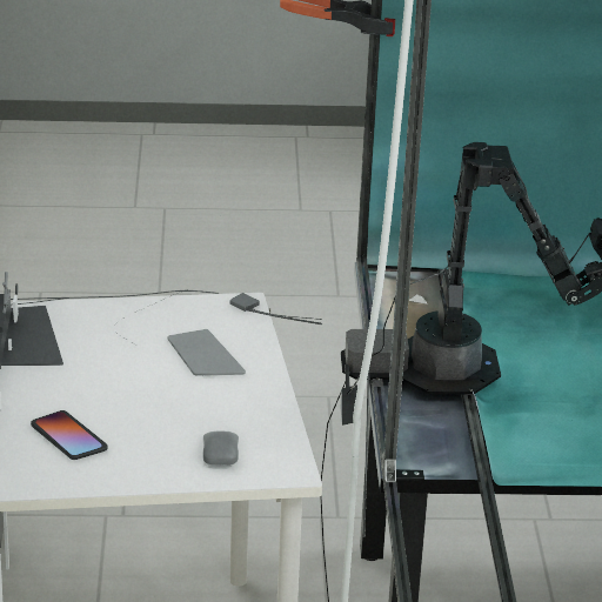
Query: dist the phone @ column 60, row 430 to the tablet @ column 207, row 353? Measure in feet.
Result: 1.2
Query: Does the mouse surpass 0.5 feet in width?
Result: No
